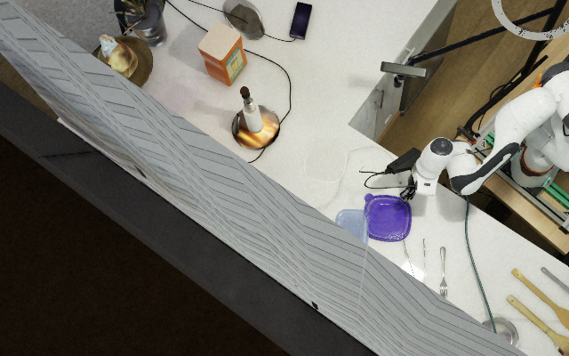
* **the wooden spatula at column 564, row 319 distance from viewpoint (metres):** 2.4
* **estimated depth of the orange container at column 231, row 63 (metres):** 2.7
* **nearer to lens (the wooden utensil at column 560, row 339 / the point at column 78, row 269):** wooden utensil at column 560, row 339
* **depth reading for the point at column 564, row 17 (metres):** 3.8
* **nearest pick (the point at column 329, row 279, the point at column 415, row 37):** point at column 329, row 279
* **d(the wooden spatula at column 564, row 319, the point at column 564, row 17) (metres):** 2.0
* **nearer of the point at column 129, row 351 and the point at column 155, row 219:** point at column 155, row 219
* **the point at column 414, row 137 camera depth (metres):** 3.7
